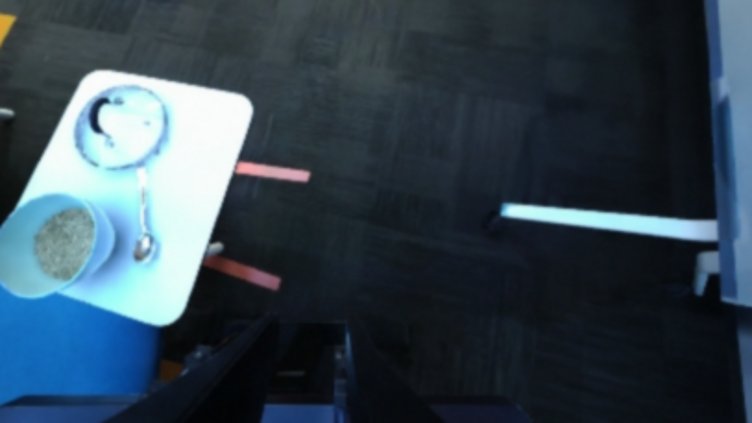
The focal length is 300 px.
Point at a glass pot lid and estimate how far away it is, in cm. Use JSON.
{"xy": [133, 120], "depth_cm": 53.5}
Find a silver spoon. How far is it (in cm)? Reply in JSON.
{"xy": [143, 250], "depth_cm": 49.7}
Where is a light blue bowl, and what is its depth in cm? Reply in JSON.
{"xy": [26, 281], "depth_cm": 44.4}
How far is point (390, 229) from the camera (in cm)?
110.9
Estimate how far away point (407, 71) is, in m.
1.274
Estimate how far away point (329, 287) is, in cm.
106.5
